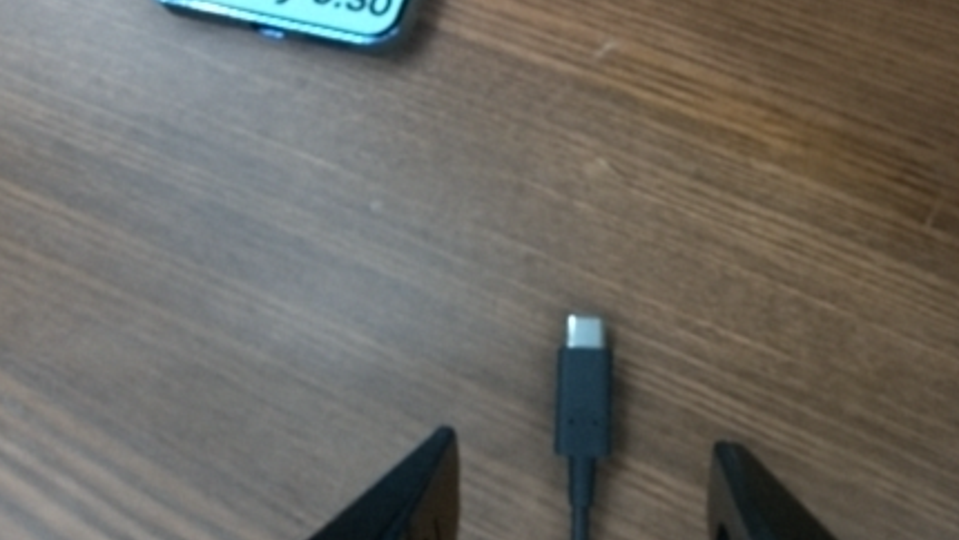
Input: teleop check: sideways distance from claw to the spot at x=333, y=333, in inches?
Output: 2 in left
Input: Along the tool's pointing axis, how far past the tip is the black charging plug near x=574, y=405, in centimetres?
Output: 3 cm
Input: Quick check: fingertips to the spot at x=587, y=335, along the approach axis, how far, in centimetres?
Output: 4 cm
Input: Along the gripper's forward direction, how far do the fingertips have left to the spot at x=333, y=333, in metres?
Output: 0.05 m
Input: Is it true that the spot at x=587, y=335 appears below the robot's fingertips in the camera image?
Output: no
